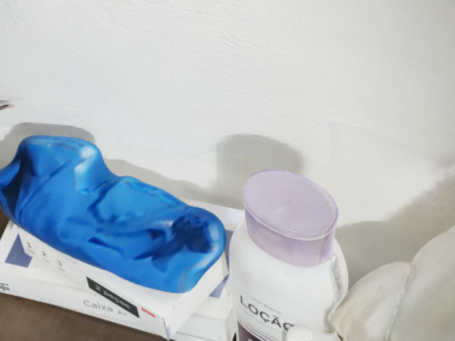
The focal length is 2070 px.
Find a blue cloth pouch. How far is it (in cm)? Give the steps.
Position in the image: (165, 254)
Edges: (12, 160), (204, 272)
Apparent size = sqrt((204 - 12)^2 + (272 - 160)^2) = 222 px
Real size: about 15.8 cm
Depth = focal length * real size / apparent size = 2070 * 15.8 / 222 = 147.3 cm
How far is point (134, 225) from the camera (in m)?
1.385
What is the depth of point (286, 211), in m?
1.268
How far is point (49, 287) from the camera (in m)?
1.437
